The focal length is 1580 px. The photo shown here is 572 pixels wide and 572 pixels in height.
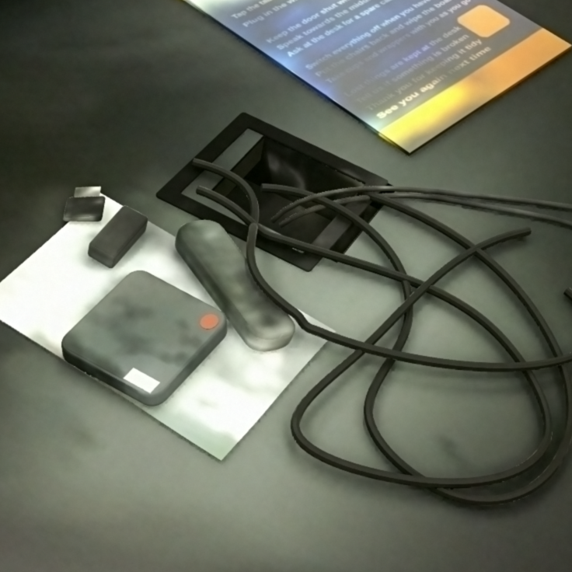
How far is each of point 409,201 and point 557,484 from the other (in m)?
0.257

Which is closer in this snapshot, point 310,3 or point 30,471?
point 30,471

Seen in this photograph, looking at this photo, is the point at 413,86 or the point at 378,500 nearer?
the point at 378,500

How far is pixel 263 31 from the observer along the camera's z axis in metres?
1.248

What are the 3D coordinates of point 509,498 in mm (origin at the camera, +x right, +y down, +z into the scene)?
(135, 128, 957)

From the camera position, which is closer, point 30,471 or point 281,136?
point 30,471

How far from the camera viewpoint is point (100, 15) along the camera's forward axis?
1.237m

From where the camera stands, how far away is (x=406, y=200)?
114.2cm

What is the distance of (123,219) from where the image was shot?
3.481 ft

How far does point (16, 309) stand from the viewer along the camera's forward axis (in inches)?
39.79

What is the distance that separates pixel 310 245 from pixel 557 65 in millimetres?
324

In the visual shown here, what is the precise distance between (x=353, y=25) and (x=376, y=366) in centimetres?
35.8

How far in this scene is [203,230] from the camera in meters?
1.063

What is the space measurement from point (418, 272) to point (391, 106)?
172 mm

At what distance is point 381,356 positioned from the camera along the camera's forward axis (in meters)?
1.017

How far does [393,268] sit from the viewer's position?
1092 mm

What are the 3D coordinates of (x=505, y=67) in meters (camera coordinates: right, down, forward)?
(0.175, -0.175, 1.264)
